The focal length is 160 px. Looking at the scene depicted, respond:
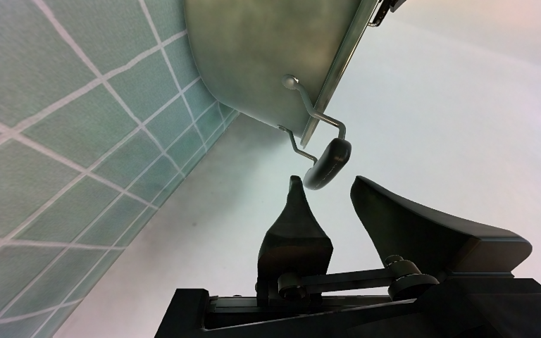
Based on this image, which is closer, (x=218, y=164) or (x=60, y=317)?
(x=60, y=317)

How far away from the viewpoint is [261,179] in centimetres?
24.9

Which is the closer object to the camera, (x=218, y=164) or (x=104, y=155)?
(x=104, y=155)

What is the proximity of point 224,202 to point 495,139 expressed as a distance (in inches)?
23.42

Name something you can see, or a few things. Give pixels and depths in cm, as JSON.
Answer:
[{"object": "pot", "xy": [249, 60], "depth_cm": 12.3}]

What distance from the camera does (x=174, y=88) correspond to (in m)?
0.146

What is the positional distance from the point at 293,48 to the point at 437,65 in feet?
2.309

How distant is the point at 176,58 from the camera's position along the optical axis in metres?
0.136

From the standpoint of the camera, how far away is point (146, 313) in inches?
6.36

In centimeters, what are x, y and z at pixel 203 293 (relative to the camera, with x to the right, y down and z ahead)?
(-2.2, 4.1, 5.4)

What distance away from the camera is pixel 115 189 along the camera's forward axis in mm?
136

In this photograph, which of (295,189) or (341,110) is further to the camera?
(341,110)

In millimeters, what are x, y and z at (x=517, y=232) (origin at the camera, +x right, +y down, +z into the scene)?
(386, 99, 257)

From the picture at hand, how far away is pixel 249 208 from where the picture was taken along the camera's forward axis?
8.84 inches

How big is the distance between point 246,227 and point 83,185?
15.3 centimetres

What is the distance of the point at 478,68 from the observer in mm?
544

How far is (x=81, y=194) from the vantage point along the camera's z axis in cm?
11.3

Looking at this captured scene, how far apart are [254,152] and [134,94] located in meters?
0.171
